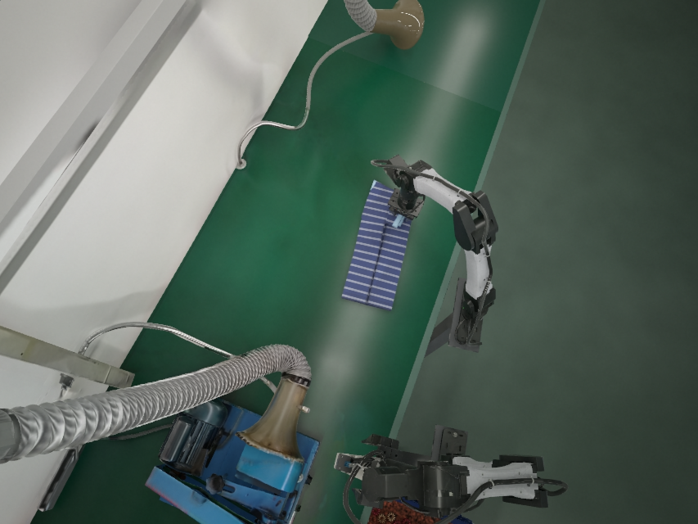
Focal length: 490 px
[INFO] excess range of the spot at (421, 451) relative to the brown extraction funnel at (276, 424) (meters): 0.91
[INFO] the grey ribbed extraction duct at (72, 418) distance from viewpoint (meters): 0.71
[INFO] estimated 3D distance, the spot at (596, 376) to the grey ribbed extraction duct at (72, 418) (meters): 2.22
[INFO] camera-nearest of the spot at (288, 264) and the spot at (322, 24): spot at (288, 264)
